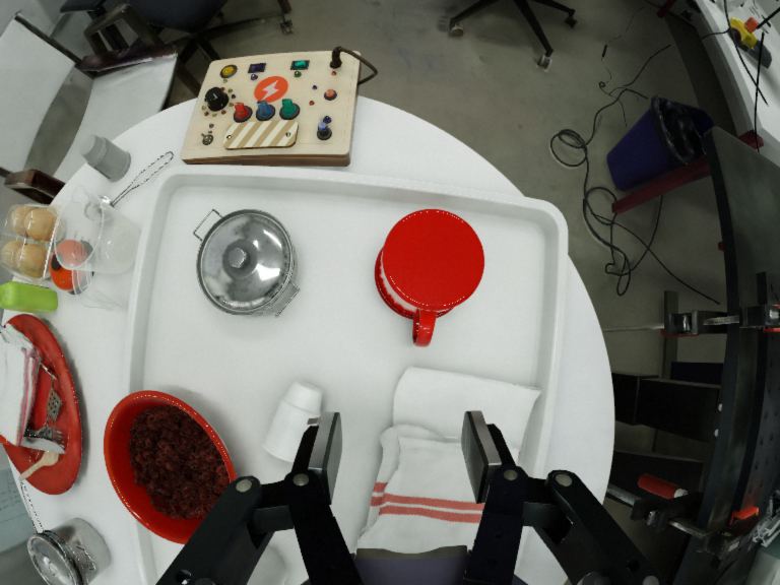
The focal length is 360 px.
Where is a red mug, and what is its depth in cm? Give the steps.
Pixel: (430, 272)
Endpoints: (386, 237), (462, 302)
Size in the image = √((462 - 386)² + (302 - 237)²) = 100 px
Physical size ≈ 7.6 cm
Depth = focal length × physical size / size in the image = 360 × 7.6 / 100 = 27.4 cm
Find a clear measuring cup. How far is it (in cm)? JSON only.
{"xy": [101, 234], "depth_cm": 25.8}
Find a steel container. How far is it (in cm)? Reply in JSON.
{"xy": [88, 542], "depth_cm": 26.2}
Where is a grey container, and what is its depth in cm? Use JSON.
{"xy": [95, 146], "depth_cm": 29.0}
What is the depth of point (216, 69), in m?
0.343
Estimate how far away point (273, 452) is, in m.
0.279
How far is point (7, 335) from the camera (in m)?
0.285
